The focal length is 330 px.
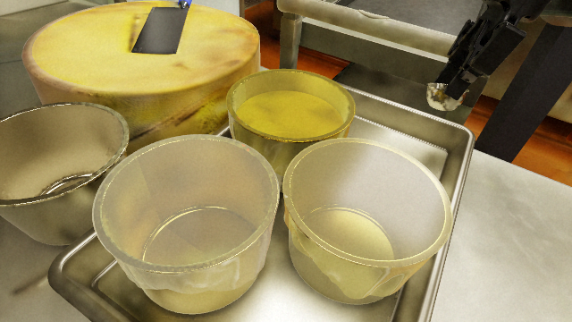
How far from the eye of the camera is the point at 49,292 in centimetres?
39.9

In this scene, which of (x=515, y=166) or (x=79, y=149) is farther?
(x=515, y=166)

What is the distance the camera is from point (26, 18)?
3.160ft

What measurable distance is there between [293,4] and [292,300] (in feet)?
1.956

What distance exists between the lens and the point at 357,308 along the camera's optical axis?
40.6 centimetres

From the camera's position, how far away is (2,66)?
76.0 cm

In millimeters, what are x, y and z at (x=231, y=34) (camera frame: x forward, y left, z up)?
(669, 113, 259)

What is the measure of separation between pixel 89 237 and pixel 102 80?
0.246m

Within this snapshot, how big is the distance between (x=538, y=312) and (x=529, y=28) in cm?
192.9

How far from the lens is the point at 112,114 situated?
0.458 m

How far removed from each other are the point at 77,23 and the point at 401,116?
0.680 meters

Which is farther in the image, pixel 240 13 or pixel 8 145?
pixel 240 13

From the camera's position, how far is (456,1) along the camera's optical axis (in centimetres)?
113.2

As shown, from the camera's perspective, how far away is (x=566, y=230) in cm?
52.7

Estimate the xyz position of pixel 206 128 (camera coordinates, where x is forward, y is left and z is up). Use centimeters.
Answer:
(58.0, 14.0, 5.8)

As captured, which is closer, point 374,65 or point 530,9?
point 530,9

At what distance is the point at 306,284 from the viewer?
0.424m

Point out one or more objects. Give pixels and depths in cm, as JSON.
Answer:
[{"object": "small bowl", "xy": [435, 89], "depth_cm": 46.6}, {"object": "cleaver", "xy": [166, 36], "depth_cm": 62.7}]
